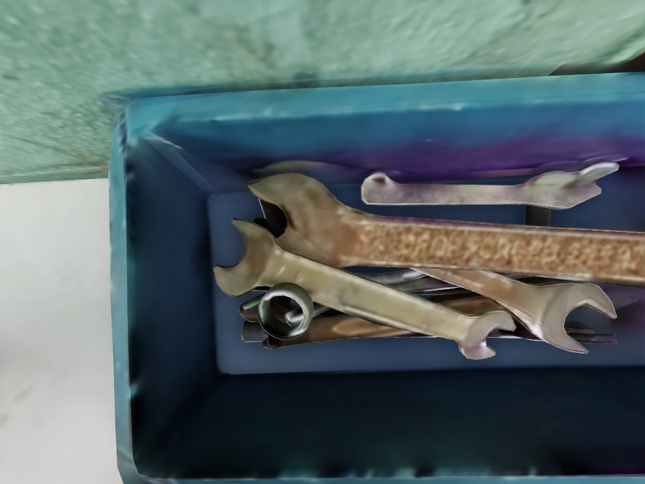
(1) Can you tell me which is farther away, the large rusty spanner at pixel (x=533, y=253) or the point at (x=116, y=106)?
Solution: The large rusty spanner at pixel (x=533, y=253)
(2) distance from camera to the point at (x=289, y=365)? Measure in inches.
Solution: 6.1 inches
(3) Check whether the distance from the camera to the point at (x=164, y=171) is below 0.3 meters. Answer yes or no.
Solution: Yes
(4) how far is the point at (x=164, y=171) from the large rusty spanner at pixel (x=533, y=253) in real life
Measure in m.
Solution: 0.146 meters
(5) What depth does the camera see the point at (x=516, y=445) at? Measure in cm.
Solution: 10.9 centimeters
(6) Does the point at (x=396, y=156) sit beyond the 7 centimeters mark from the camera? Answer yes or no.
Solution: Yes
